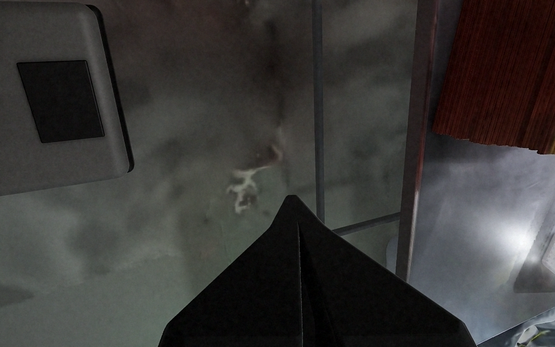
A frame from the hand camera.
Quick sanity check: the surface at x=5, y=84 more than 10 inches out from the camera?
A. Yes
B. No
A
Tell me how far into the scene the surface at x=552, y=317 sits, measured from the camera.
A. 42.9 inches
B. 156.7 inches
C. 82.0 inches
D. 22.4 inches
A
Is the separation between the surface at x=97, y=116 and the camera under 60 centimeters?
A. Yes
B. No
B
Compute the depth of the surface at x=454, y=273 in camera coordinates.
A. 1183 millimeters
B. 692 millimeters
B
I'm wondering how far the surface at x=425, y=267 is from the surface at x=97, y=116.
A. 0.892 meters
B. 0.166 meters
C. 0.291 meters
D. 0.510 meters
A
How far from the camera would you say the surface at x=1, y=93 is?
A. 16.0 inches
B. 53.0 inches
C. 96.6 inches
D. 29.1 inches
D
